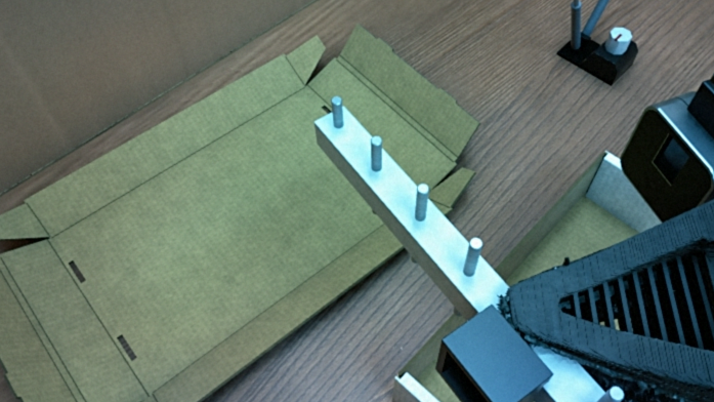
What depth would a depth sensor at the camera report for the white bar at (503, 357) (m)? Roughly is fine. Digits only. 0.19
Guess how far the knobbed black block at (607, 56) is from the lens. (in m) Roughly is fine. Digits only. 0.65
Find the depth of the point at (14, 364). (in m) Roughly is fine. Digits only. 0.46
What's the range from the camera to the point at (26, 177) (m)? Roughly is fine. Digits only. 0.60
